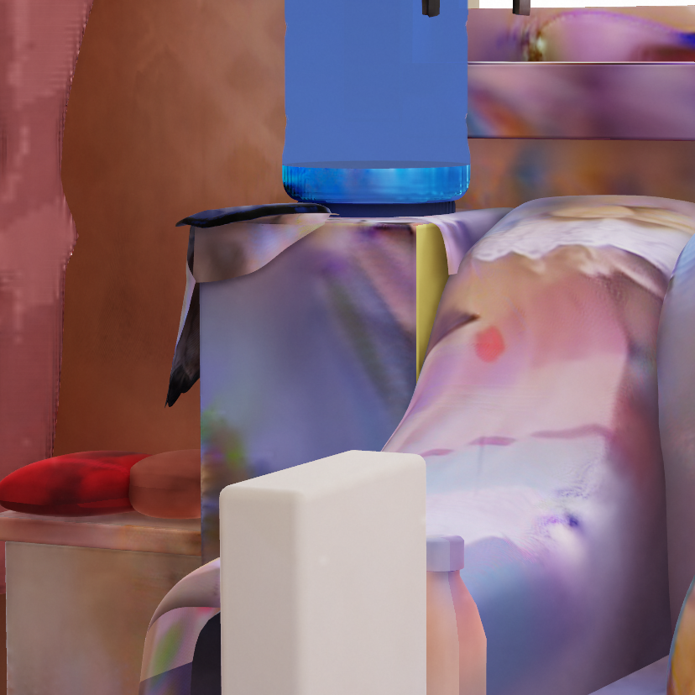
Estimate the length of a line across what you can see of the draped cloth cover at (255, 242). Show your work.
Actual span ≈ 4.8 cm
Endpoints: (254, 223), (258, 268)
Apparent span = √((258 − 254)² + (268 − 223)²) = 45 px
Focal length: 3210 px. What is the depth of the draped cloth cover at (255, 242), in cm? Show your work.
Depth = focal length × actual span ÷ apparent span = 3210 × 4.8 ÷ 45 = 342.4 cm
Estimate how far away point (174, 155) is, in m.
3.744
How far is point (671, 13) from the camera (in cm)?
354.3
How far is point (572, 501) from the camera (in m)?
3.073
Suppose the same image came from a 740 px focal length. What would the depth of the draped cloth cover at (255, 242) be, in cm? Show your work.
Depth = focal length × actual span ÷ apparent span = 740 × 4.8 ÷ 45 = 78.9 cm
